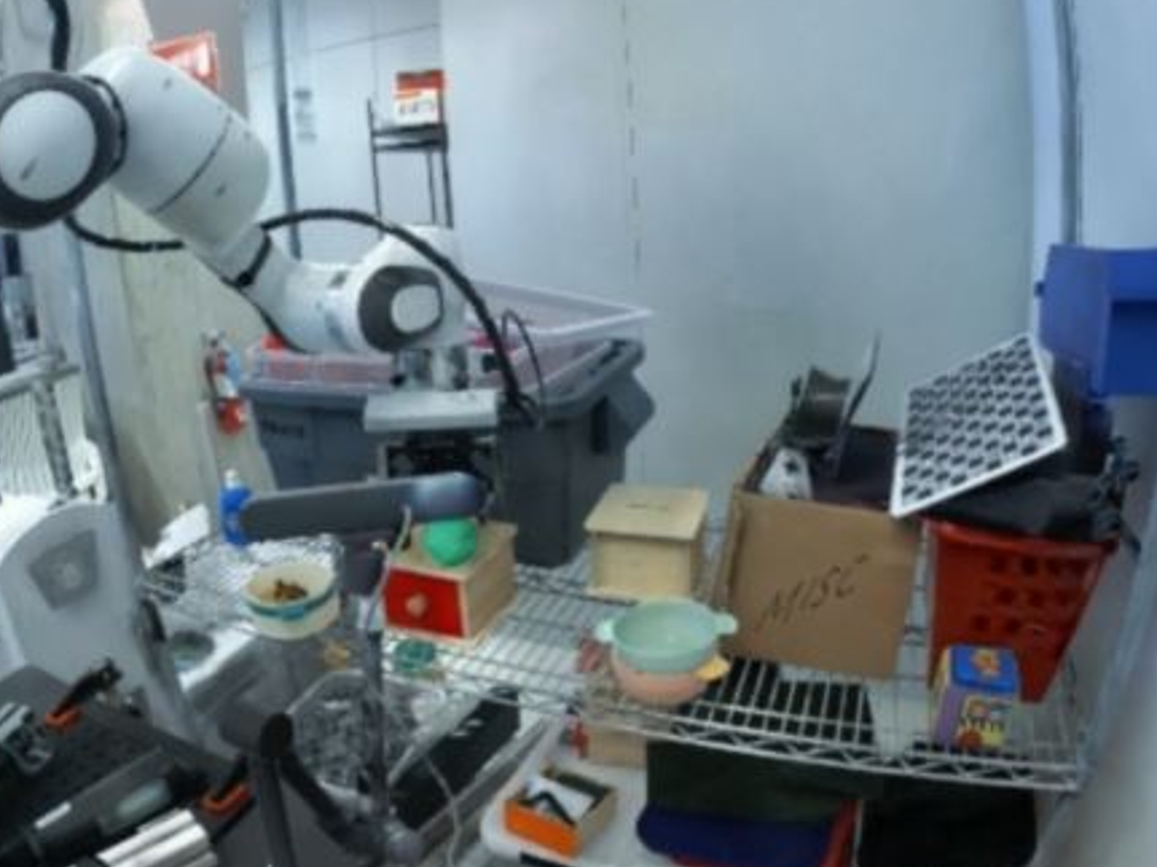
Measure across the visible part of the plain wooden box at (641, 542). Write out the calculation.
Real size ≈ 15.5 cm
Edges: (591, 540), (703, 545)
Size in the image = √((703 - 591)² + (545 - 540)²) = 112 px
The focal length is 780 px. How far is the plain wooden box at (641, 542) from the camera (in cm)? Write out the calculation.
Depth = focal length × real size / size in the image = 780 × 15.5 / 112 = 107.9 cm
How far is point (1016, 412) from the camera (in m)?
0.713
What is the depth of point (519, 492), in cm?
108.8
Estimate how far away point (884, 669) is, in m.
0.800
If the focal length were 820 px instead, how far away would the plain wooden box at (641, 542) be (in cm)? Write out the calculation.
Depth = focal length × real size / size in the image = 820 × 15.5 / 112 = 113.5 cm
